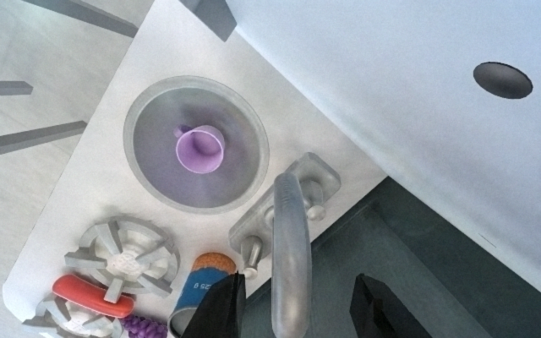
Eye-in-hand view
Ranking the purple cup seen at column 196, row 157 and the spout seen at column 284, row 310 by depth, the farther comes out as the purple cup.
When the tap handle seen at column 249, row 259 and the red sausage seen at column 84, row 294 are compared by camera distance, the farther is the red sausage.
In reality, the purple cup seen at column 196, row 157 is 54 millimetres wide.
